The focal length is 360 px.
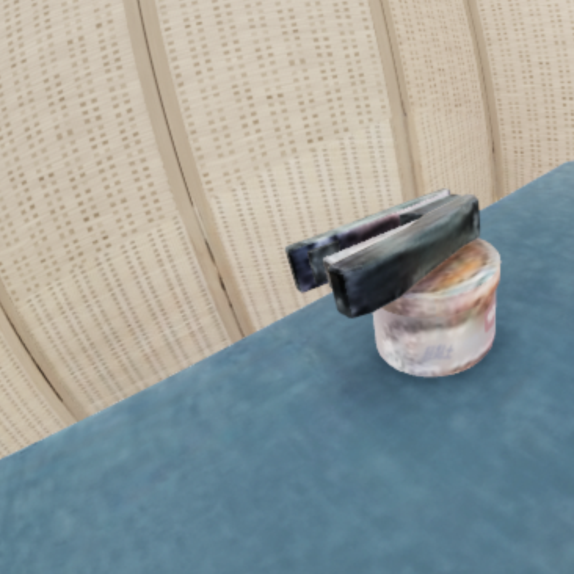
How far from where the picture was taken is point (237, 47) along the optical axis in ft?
1.941

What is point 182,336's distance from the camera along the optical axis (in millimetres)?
795

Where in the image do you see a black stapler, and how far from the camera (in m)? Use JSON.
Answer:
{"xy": [352, 262], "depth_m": 0.169}

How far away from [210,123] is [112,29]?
0.286 m

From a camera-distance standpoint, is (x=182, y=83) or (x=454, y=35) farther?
(x=454, y=35)

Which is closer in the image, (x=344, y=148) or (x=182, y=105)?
(x=182, y=105)

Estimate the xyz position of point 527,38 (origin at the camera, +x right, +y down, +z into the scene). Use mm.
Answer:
(681, -723, 703)

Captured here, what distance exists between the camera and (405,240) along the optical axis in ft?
0.572

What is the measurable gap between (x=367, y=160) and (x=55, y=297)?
2.428 feet

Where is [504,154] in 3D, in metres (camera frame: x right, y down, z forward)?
(0.712, -0.435, 0.986)

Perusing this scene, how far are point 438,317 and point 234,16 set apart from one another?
68.6 cm

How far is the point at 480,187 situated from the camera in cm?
101.0

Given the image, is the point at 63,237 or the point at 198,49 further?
the point at 63,237

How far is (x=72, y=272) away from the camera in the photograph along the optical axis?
65.7cm

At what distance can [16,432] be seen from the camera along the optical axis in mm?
663

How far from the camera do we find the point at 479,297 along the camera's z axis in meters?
0.173

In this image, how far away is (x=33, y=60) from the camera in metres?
0.476

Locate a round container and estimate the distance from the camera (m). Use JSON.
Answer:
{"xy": [405, 342], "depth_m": 0.201}

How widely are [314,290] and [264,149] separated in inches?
13.58
